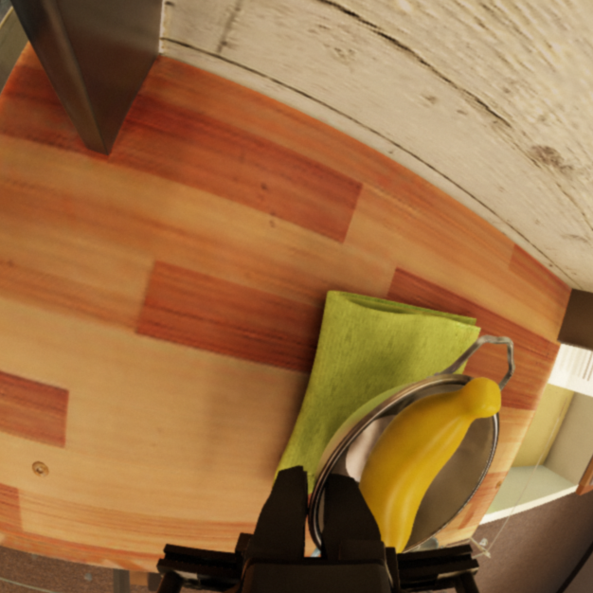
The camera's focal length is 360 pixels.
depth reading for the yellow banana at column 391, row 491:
0.124 m.
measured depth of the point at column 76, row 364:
0.120 m.
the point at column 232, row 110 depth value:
0.126 m.
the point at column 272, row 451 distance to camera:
0.157 m.
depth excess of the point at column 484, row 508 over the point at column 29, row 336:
0.133 m.
